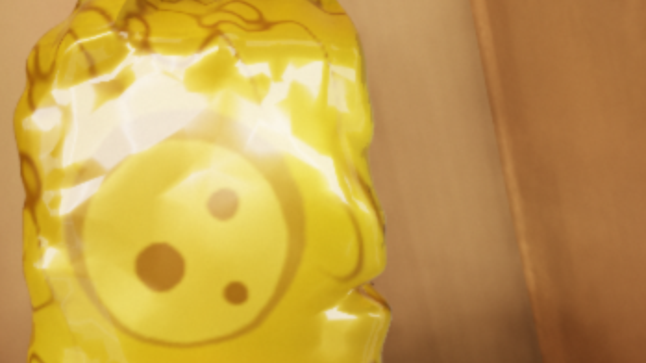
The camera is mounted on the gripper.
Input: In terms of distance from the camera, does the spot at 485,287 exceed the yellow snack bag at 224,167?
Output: yes
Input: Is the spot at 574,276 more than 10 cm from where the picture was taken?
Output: yes
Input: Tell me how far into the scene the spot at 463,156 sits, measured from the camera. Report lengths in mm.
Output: about 239 mm
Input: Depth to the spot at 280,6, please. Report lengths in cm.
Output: about 9.3 cm
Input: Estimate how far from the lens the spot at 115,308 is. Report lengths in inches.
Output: about 3.2 in
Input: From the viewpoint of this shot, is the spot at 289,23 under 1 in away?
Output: no
